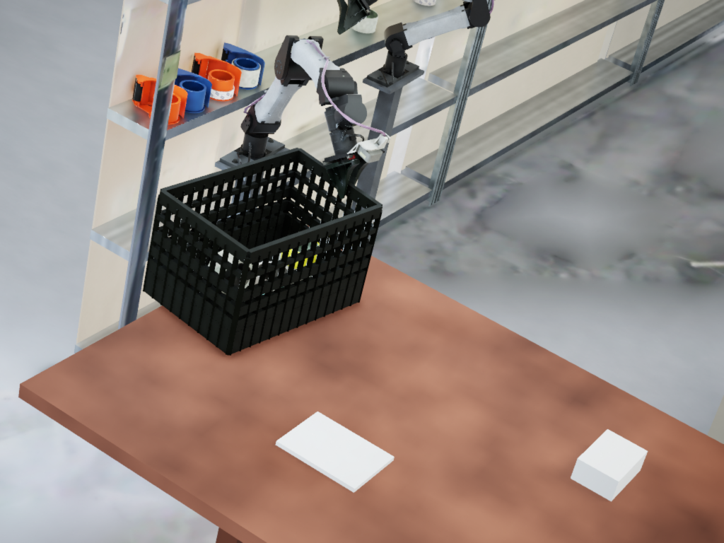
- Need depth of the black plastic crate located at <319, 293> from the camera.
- Estimated at 3.58 m.
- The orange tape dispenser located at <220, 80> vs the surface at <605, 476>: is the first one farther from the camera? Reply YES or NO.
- YES.
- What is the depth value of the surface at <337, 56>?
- The depth is 4.80 m.
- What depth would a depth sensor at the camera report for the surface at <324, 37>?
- I'd say 4.90 m.
